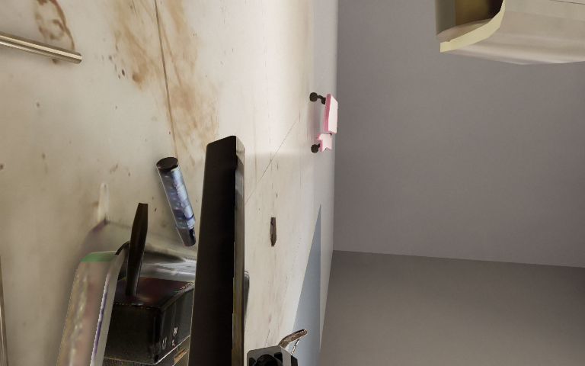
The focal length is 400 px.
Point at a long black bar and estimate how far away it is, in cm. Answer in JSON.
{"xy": [224, 256], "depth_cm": 29.7}
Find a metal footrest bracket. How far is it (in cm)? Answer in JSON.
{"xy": [289, 338], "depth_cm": 104.4}
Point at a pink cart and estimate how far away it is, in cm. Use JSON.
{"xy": [327, 123], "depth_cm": 190.6}
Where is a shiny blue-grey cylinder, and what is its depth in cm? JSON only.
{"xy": [177, 188], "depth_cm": 51.8}
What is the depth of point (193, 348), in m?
0.265
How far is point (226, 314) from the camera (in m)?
0.270
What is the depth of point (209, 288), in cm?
28.6
